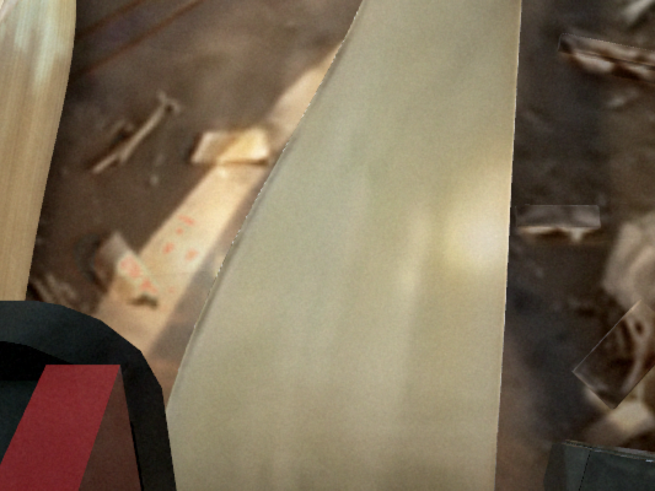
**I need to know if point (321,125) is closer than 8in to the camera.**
Yes

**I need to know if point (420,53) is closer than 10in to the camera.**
Yes

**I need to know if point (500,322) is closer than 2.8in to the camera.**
No

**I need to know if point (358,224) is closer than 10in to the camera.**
Yes

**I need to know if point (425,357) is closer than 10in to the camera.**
Yes

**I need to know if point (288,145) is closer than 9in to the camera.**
Yes

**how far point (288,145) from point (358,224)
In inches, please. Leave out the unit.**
0.9

